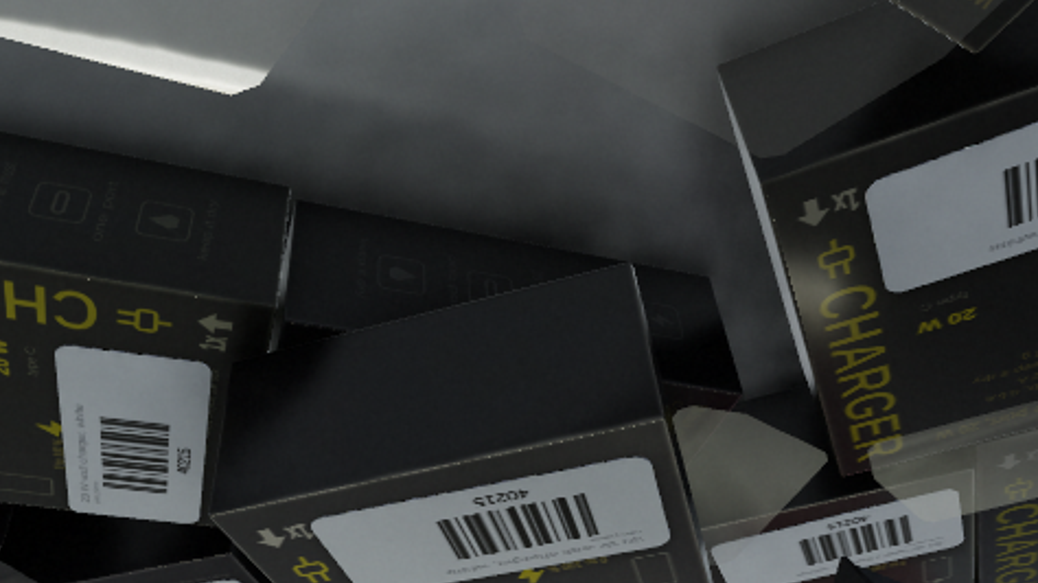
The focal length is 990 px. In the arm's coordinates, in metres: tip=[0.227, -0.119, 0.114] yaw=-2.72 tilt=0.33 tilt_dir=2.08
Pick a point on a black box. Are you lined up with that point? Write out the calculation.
Black box: pixel (458, 492)
Going straight down, the gripper lands at: (402, 9)
Offset right in the image ~ 0.008 m
Offset up in the image ~ -0.044 m
Image right, in the arm's axes = (cos(yaw), sin(yaw)) = (cos(-2.72), sin(-2.72)) = (-0.912, -0.409)
Image up, in the arm's axes = (-sin(yaw), cos(yaw)) = (0.409, -0.912)
Move = offset right * image right + offset up * image up = 0.008 * (-0.912, -0.409) + (-0.044) * (0.409, -0.912) = (-0.025, 0.037) m
New position = tip + move = (0.227, -0.119) + (-0.025, 0.037) = (0.202, -0.082) m
Length of the move = sqrt((-0.025)**2 + 0.037**2) = 0.045 m
Lined up (within 0.02 m)? 0.045 >= 0.02, so no
